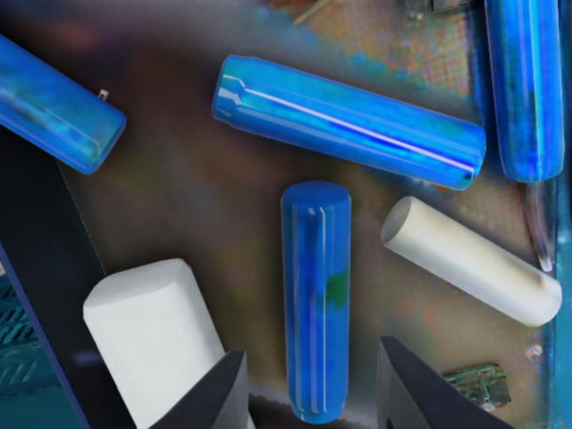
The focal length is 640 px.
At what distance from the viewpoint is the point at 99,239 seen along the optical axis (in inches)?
5.71

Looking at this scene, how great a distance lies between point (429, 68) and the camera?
4.99 inches

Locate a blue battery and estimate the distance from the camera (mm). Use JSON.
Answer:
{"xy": [312, 367], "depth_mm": 141}

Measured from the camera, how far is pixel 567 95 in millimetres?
127

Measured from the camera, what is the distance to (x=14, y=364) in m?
0.803

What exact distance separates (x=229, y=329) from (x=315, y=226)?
0.141ft

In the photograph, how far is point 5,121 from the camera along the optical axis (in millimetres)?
120

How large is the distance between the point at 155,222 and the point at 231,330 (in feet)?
0.107

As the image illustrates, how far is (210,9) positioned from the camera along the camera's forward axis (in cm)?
12.3

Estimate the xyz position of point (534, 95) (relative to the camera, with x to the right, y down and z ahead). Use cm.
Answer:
(4.5, -2.2, 11.6)

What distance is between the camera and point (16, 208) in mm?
144

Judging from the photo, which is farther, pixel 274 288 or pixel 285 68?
pixel 274 288

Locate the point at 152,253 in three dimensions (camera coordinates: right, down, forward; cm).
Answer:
(-3.0, 0.9, 14.6)

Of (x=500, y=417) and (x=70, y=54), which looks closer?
(x=70, y=54)

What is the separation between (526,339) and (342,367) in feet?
0.154

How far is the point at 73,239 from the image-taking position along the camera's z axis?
0.481ft

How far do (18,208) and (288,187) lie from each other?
0.060 metres
